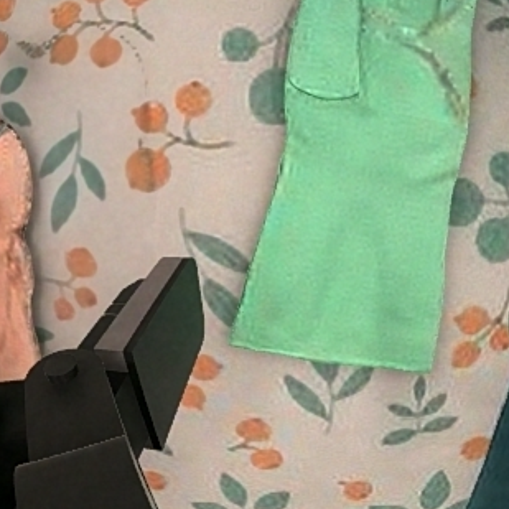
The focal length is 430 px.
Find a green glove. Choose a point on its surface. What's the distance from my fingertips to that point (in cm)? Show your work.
Where the fingertips would meet: at (362, 291), depth: about 9.8 cm
Green glove: at (389, 63), depth: about 22.9 cm
Forward = object depth - fingertip depth = 22.9 - 9.8 = 13.1 cm
Right of the fingertips: about 3.1 cm
Down from the fingertips: about -11.5 cm
Straight-line distance = sqrt(forward^2 + right^2 + down^2) = sqrt(13.1^2 + 3.1^2 + (-11.5)^2) = 17.7 cm
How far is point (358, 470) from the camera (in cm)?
29.5
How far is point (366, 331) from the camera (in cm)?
26.2
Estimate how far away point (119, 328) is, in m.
0.063
